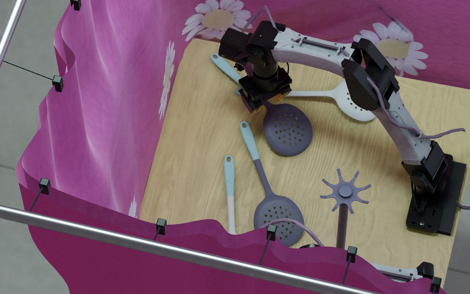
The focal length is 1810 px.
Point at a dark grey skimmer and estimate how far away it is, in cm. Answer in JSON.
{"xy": [271, 137], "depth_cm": 406.8}
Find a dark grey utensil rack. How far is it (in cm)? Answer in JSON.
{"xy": [341, 195], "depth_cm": 356.0}
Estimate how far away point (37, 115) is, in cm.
501.0
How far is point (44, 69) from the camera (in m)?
5.085
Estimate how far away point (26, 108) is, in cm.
502.2
